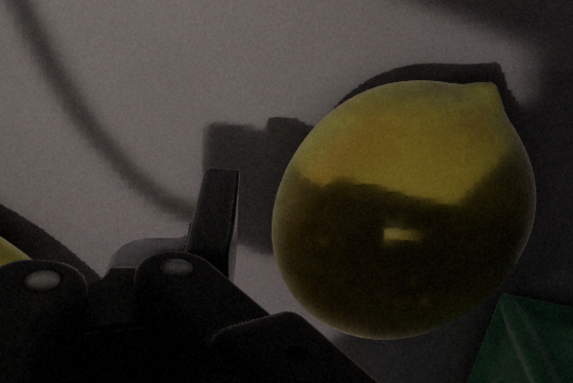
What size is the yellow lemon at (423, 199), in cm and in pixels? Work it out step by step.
Physical span ≈ 5.6 cm
Edges: (277, 267), (526, 152)
Span in the image = √((526 - 277)² + (267 - 152)²) = 274 px
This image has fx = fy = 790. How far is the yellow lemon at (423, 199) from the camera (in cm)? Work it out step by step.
Distance from the camera = focal length · physical span / span in the image = 790 · 5.6 / 274 = 16.1 cm
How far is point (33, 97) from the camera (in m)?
0.198
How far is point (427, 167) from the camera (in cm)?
14.9
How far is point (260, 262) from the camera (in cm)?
21.5
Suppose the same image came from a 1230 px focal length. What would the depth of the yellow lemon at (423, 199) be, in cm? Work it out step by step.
Distance from the camera = focal length · physical span / span in the image = 1230 · 5.6 / 274 = 25.1 cm
